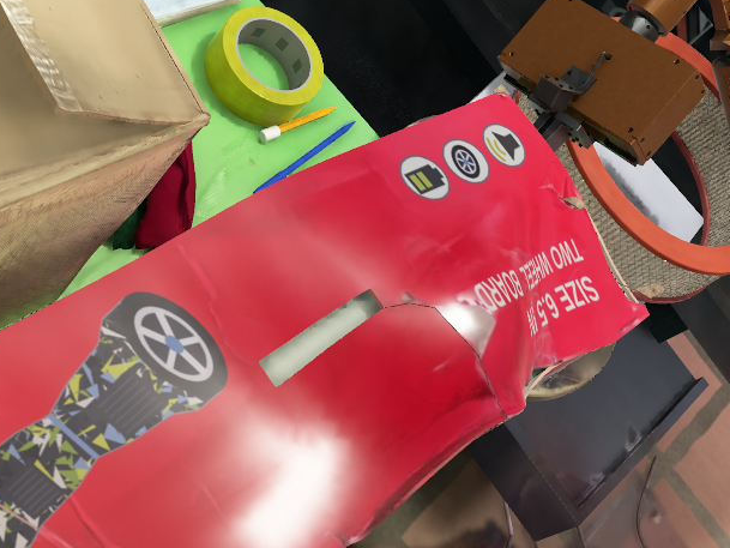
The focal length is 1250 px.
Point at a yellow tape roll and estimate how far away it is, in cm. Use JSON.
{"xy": [246, 26], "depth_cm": 119.8}
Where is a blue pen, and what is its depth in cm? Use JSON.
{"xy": [323, 144], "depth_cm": 122.1}
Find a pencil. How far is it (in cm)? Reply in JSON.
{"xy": [275, 130], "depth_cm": 119.2}
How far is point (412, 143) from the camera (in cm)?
94.1
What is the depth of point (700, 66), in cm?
131.8
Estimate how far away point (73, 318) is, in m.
0.763
